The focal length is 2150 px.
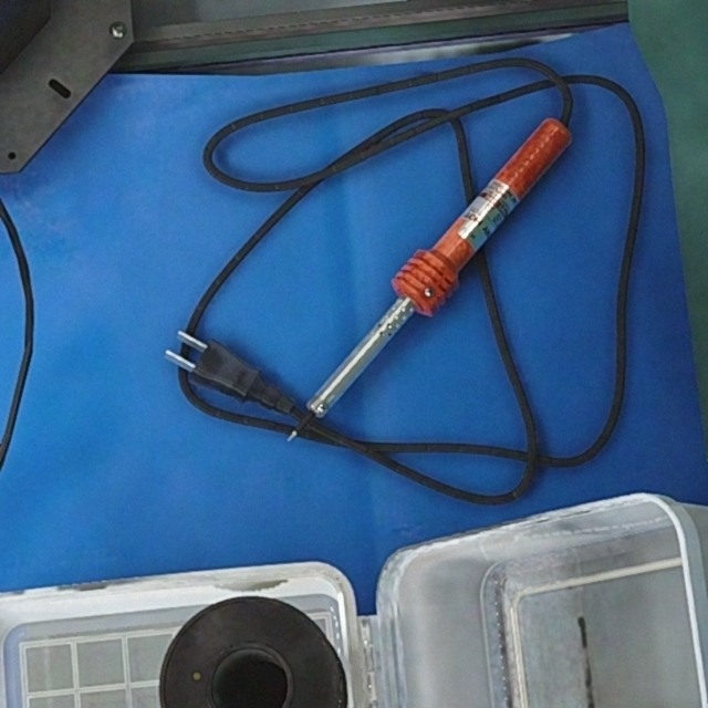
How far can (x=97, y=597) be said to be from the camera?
38.14 inches

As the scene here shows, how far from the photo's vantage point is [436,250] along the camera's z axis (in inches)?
40.94

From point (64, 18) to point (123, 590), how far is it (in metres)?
0.290

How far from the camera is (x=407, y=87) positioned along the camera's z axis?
1066 mm

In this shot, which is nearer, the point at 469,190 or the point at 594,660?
the point at 594,660

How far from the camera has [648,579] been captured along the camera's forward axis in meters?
0.926

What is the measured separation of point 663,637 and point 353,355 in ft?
0.688

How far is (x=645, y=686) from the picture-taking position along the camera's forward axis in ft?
3.036

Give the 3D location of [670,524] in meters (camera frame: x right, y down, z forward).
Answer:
(0.134, 0.072, 0.911)

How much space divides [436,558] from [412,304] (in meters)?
0.136

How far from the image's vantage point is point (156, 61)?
3.500 ft

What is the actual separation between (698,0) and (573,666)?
32.5 cm

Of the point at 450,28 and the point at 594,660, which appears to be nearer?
the point at 594,660

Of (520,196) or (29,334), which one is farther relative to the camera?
(520,196)

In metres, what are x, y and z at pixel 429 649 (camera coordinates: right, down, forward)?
(0.034, 0.133, 0.968)

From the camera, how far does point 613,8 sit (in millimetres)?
1064

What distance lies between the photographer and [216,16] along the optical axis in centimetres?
109.2
